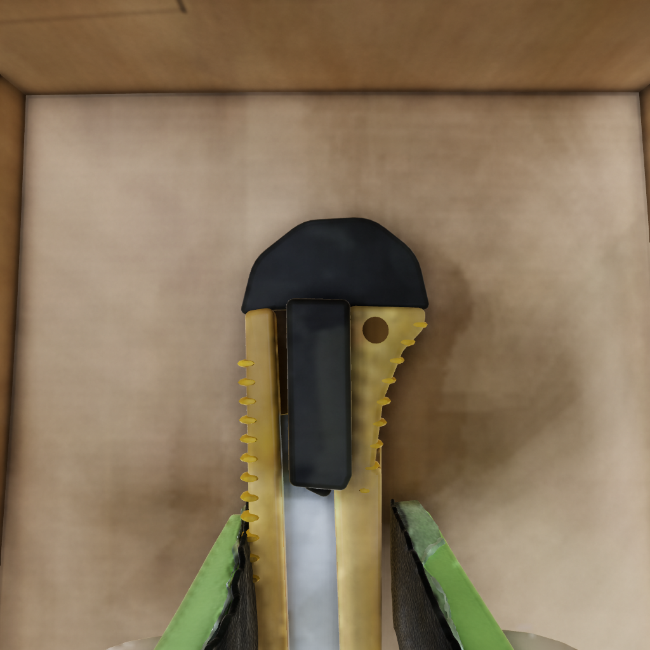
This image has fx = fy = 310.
Relative to the camera, is the spot at pixel <223, 441> nearer than the yellow box cutter located at <323, 558>?
no
What distance separates the spot at pixel <378, 482> from the camera? Measure in cm.
5.7 cm
Tell me the distance from the camera to the spot at pixel <337, 249>. Measure in cm.
6.0 cm
Please verify whether the lens is less than 4.7 cm from the spot at pixel <84, 490>.
no
Which one is less deep in the scene, the spot at pixel <551, 408> or the spot at pixel <289, 262>?
the spot at pixel <289, 262>
quick q: the spot at pixel <66, 634> under 4.6 cm from the cam?
no
